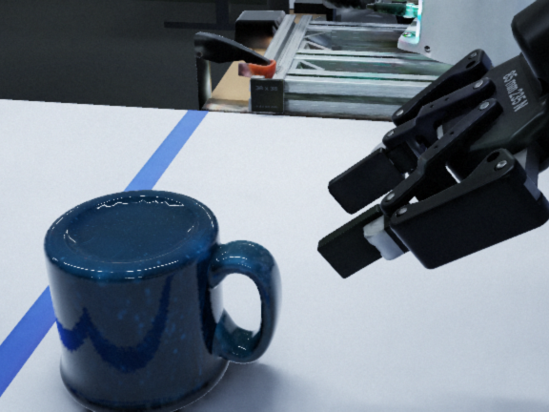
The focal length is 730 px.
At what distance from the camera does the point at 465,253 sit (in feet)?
0.966

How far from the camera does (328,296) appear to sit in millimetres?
504

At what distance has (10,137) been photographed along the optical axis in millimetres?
753

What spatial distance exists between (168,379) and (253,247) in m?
0.085

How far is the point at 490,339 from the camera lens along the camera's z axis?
1.514 feet

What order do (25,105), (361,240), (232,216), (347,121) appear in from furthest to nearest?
(25,105), (347,121), (232,216), (361,240)

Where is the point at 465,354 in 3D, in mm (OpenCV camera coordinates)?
(118, 92, 449)

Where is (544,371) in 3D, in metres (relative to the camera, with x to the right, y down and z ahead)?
(0.162, 0.099, 0.434)

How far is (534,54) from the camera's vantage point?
0.950 ft

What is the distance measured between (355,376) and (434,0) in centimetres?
48.0

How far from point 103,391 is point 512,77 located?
0.267 m

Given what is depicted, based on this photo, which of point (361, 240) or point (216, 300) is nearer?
point (361, 240)

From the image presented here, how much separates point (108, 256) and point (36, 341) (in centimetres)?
11.8

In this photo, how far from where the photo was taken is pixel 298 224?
1.939 feet

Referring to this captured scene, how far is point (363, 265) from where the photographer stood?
1.121 ft

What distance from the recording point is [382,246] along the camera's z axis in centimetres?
32.0

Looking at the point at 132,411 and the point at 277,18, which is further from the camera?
the point at 277,18
